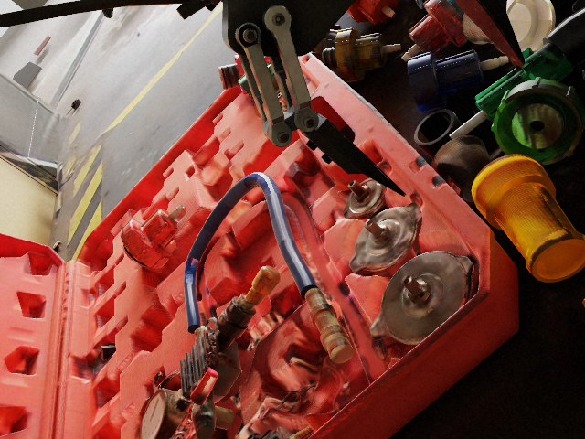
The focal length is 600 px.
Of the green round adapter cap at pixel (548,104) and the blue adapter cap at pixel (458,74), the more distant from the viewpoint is the blue adapter cap.
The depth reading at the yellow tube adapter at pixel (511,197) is 15 inches.
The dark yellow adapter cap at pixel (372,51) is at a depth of 26 inches.
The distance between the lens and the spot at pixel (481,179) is 16 inches.
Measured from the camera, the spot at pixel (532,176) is 15 inches away.
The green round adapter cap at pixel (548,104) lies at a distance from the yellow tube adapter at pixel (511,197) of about 3 inches.
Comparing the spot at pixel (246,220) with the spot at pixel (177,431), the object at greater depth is the spot at pixel (246,220).
